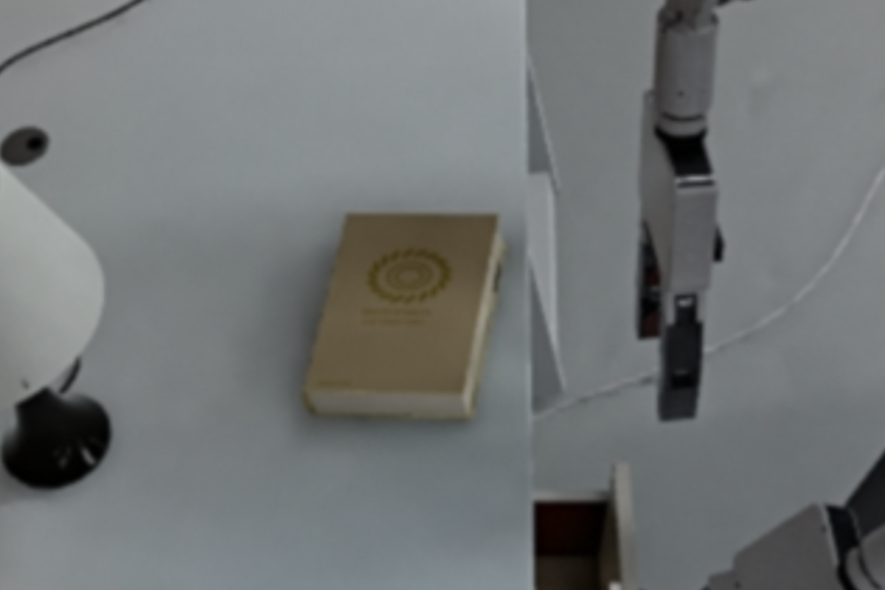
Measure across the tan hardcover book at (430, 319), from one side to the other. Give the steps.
Physical size ≈ 16.0 cm
Edges: (326, 299), (488, 330)
Size in pixels = √((488 - 326)² + (330 - 299)²) = 165 px
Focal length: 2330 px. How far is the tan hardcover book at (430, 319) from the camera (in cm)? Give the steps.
Distance = focal length · physical size / size in pixels = 2330 · 16.0 / 165 = 225.9 cm
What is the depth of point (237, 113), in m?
2.484
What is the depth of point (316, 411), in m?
2.216
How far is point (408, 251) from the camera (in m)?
2.279
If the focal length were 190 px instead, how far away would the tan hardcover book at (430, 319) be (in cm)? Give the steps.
Distance = focal length · physical size / size in pixels = 190 · 16.0 / 165 = 18.4 cm
